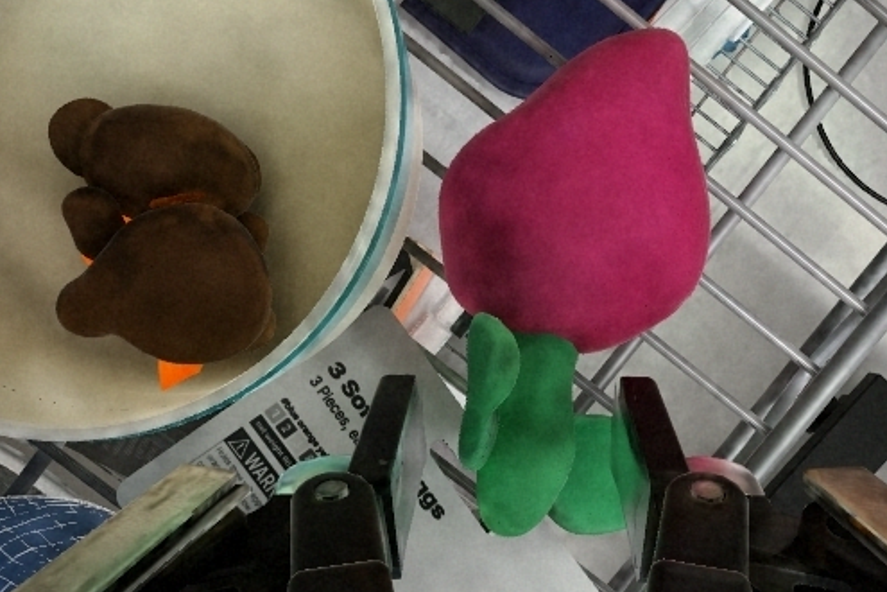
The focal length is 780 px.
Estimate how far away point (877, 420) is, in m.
0.850
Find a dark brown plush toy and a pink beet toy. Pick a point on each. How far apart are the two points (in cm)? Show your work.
Dark brown plush toy: pixel (155, 278), depth ≈ 15.9 cm
Pink beet toy: pixel (570, 198), depth ≈ 15.2 cm
Offset in the image plane ≈ 8.6 cm
Depth offset = 15.9 − 15.2 = 0.7 cm
Straight-line distance = √(offset in the image plane² + depth offset²) = √(8.6² + 0.7²) = 8.6 cm
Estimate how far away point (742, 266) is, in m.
0.931
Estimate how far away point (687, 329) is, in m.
0.936
